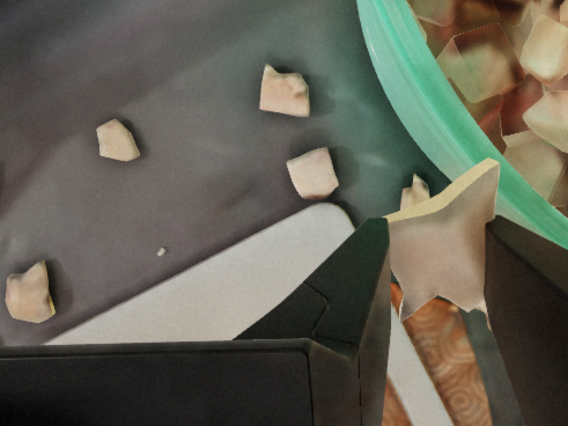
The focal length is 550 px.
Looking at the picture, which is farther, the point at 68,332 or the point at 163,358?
the point at 68,332

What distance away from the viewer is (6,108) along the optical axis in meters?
0.28

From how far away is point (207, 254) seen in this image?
11.13 inches

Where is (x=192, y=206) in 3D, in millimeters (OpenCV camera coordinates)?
(-43, -4, 281)

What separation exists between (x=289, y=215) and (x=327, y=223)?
21 mm

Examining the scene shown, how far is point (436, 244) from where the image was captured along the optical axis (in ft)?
0.33

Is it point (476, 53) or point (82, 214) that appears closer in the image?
point (476, 53)

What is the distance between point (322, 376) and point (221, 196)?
24.0 cm

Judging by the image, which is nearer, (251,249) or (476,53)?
(476,53)

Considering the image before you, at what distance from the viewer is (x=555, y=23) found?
0.16m

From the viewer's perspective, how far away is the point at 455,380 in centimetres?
28.0

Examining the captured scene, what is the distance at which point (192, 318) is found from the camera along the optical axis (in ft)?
0.91

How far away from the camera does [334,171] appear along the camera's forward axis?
0.909 feet

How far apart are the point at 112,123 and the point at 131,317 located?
0.09 m

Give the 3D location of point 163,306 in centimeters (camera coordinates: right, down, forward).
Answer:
(-5.4, 4.3, 27.7)

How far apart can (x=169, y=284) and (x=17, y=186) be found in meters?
0.09

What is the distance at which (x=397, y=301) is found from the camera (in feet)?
0.92
